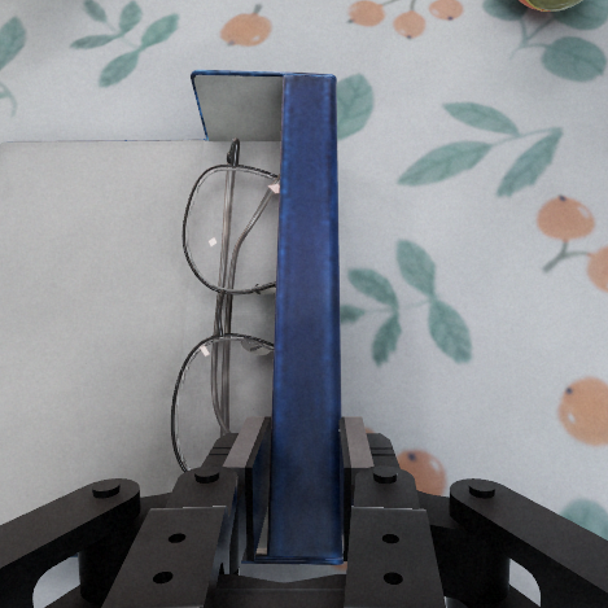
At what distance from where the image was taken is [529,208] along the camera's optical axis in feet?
0.725

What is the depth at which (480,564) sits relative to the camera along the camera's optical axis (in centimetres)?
9.4

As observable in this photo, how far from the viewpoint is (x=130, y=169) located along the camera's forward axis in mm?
218

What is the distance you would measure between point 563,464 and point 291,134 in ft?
0.490

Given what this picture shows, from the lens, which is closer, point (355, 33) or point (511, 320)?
point (511, 320)

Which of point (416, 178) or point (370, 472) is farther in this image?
point (416, 178)

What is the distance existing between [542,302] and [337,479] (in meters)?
0.119

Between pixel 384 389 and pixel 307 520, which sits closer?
pixel 307 520

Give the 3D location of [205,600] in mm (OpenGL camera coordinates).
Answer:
(-12, -36, -63)

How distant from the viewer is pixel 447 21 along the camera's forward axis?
0.873ft

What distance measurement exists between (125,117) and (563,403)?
0.227 meters

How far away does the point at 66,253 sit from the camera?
20.3 cm

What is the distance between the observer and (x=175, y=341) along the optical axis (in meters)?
0.187

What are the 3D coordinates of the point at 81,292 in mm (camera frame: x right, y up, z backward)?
(-82, 4, -197)

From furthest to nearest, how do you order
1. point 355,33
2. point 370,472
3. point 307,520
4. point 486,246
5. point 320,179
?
point 355,33 → point 486,246 → point 320,179 → point 307,520 → point 370,472

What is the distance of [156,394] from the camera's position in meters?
0.180

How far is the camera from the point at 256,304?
0.628 feet

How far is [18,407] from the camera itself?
0.592ft

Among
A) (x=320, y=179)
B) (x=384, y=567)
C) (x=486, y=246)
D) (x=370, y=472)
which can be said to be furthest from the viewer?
(x=486, y=246)

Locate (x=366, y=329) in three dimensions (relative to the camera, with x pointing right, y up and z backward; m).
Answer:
(0.025, -0.010, -0.203)

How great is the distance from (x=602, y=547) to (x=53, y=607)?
0.097 meters

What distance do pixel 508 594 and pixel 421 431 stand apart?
90 mm

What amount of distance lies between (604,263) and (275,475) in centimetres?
16.2
